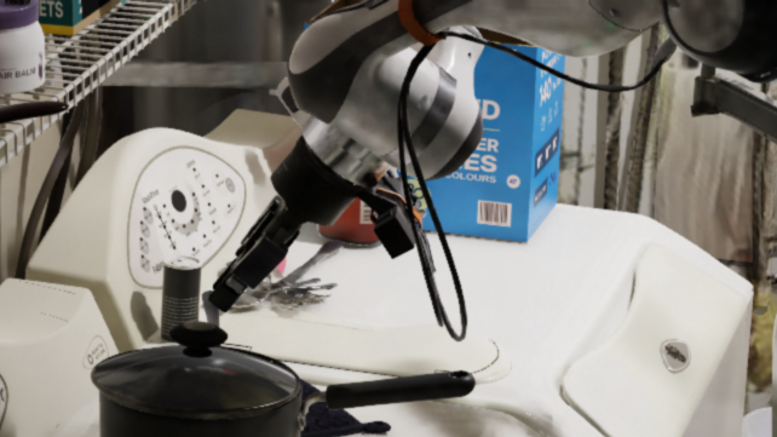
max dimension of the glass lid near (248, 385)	0.18 m
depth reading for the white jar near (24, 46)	2.62 m
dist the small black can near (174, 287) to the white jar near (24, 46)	0.36 m
